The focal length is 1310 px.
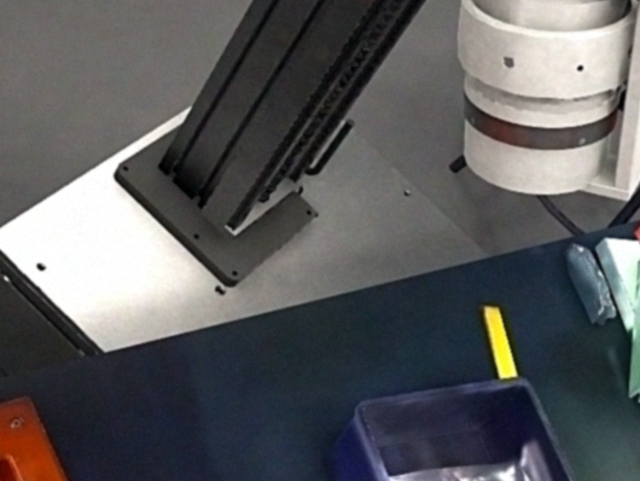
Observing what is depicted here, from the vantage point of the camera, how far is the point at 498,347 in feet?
3.627

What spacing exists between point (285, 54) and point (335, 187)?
330 millimetres

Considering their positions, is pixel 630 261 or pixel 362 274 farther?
pixel 362 274

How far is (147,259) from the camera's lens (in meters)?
1.448

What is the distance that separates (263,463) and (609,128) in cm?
37.1

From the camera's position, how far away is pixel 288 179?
1.532 metres

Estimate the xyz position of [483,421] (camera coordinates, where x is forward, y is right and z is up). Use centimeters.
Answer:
(103.3, 12.9, -14.2)

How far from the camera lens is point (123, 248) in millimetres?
1442

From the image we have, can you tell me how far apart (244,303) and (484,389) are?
1.741ft

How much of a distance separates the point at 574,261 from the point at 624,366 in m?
0.106

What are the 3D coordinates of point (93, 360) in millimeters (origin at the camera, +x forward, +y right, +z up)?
(932, -158, -84)

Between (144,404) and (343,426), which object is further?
(343,426)

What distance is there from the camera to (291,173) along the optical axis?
1526 millimetres

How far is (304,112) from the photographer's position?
51.40 inches

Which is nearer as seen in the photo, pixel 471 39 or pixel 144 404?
pixel 471 39

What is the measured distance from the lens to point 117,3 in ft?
7.447

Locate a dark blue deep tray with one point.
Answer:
[364, 471]

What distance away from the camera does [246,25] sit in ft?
4.365
